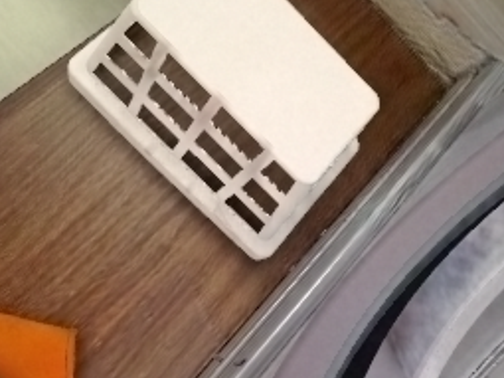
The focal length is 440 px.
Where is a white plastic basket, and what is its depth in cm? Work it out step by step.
Location: (313, 125)
Opposite edges: (158, 169), (306, 21)
Apparent size = sqrt((306 - 158)^2 + (169 - 21)^2) = 209 px
True size: about 9.9 cm
Depth = focal length * true size / apparent size = 440 * 9.9 / 209 = 20.8 cm
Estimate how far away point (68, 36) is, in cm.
37.6
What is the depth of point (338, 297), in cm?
13.8
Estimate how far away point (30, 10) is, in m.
0.37
